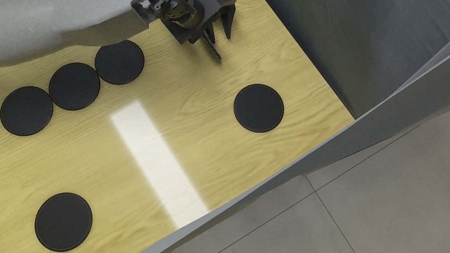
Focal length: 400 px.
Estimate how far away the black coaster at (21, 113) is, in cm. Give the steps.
True size ≈ 11.3 cm
Opposite edges: (2, 123), (51, 99)
Size in the image = √((51 − 2)² + (123 − 99)²) = 55 px
Depth = focal length × true size ÷ size in the image = 400 × 11.3 ÷ 55 = 82.2 cm
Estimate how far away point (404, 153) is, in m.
1.641
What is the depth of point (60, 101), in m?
0.886
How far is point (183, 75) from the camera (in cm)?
92.1
